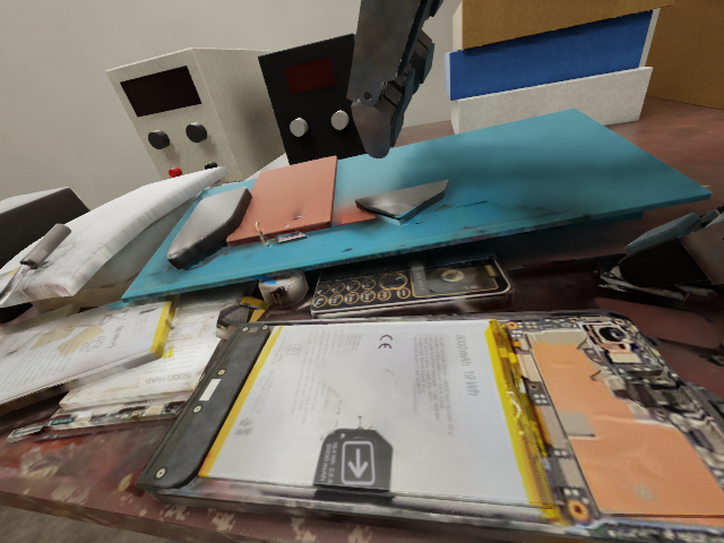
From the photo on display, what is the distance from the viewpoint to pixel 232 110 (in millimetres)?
419

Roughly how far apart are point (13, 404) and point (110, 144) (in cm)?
83.4

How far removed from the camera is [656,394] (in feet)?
0.30

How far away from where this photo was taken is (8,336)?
0.571 feet

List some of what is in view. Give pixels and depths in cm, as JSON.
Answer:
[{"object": "opened phone", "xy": [568, 462], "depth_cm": 8.1}, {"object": "light blue slab", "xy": [592, 179], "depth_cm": 16.3}, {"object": "blue box", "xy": [626, 36], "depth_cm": 31.3}, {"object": "orange rectangular plate", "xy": [306, 186], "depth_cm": 22.0}, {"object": "dark grey slab", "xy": [224, 221], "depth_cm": 19.0}]

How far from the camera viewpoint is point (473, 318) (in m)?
0.13

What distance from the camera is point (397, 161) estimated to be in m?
0.23

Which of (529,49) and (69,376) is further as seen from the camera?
(529,49)

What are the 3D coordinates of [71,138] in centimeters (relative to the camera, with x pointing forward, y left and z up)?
(72.8, 67.9, 31.1)

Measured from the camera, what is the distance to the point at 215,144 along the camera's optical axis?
1.350 ft

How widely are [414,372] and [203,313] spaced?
121mm

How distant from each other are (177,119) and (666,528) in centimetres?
51.8

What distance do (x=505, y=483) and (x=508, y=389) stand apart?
0.091 feet

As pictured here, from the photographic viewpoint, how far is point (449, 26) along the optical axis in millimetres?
629

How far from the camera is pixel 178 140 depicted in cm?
41.8

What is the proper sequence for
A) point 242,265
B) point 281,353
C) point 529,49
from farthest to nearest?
1. point 529,49
2. point 242,265
3. point 281,353

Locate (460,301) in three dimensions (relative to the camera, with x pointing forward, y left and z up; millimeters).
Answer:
(137, -44, -13)

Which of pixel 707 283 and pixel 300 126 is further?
pixel 300 126
